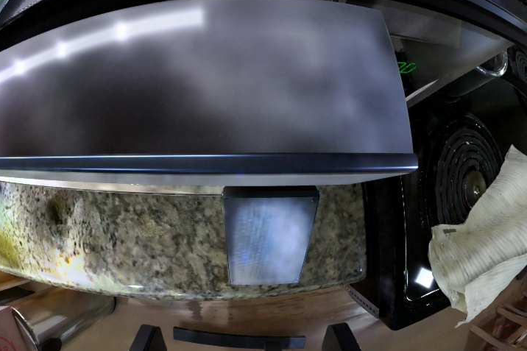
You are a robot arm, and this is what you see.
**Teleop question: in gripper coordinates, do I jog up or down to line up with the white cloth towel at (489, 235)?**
Shift down.

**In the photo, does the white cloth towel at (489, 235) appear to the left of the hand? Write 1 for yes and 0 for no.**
0

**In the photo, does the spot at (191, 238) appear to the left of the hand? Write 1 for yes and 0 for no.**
1

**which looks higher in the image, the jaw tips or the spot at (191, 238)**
In the image, the spot at (191, 238) appears higher than the jaw tips.

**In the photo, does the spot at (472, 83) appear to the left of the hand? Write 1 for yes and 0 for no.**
0

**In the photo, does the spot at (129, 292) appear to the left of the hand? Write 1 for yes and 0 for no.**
1

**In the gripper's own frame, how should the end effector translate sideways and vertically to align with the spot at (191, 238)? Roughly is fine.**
Move 7 cm left and 7 cm down.

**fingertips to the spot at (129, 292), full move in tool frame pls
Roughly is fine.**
Go 17 cm left, 16 cm down and 19 cm forward.

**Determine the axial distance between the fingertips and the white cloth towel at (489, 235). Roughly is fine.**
It's 10 cm.

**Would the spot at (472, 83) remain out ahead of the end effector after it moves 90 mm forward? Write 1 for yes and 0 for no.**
1

